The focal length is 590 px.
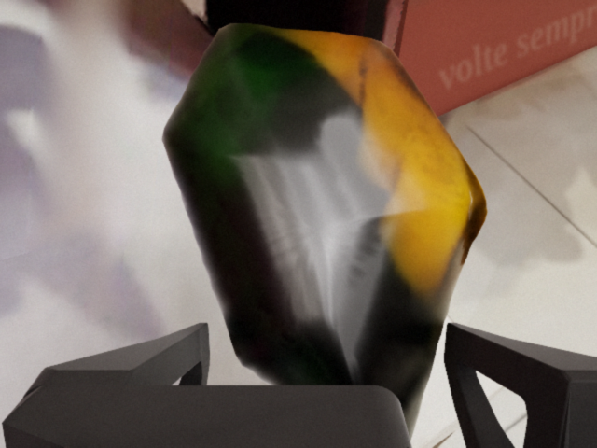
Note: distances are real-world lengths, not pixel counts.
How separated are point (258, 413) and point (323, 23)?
0.597 metres

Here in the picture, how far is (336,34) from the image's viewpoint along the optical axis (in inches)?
7.65

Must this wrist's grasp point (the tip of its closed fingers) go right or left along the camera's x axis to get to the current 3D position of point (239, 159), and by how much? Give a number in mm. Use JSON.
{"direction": "left", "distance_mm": 25}

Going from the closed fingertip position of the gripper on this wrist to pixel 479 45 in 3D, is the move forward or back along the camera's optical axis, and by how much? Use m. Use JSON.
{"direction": "forward", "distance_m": 0.726}

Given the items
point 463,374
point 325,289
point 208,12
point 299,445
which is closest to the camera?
point 299,445

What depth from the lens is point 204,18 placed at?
0.547 m

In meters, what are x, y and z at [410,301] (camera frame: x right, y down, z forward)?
(0.031, 0.021, 0.163)

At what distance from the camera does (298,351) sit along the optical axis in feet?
0.500

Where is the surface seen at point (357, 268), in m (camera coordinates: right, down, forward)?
(0.016, 0.012, 0.156)

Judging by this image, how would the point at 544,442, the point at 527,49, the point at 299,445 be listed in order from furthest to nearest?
1. the point at 527,49
2. the point at 544,442
3. the point at 299,445

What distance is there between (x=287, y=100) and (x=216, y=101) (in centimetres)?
2.0

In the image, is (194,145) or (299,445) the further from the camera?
(194,145)

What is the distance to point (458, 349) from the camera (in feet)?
0.570

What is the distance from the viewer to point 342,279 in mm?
154

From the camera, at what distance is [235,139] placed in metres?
0.160

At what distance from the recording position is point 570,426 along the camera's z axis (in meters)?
0.113

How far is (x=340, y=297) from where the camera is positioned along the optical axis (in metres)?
0.153

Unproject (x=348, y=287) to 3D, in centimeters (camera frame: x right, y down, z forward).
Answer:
(1.3, 1.7, 15.4)

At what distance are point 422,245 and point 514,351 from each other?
0.041 metres

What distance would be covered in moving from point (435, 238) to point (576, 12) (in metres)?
1.014

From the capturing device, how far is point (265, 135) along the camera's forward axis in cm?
15.9

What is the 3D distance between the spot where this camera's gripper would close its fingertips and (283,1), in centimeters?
47.5

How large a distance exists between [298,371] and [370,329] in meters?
0.022

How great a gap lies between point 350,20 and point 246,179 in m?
0.509

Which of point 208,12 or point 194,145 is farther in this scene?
point 208,12

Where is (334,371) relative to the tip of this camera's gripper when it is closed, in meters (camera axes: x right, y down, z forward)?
(0.000, 0.000, -0.038)

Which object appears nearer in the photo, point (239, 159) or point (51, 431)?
point (51, 431)
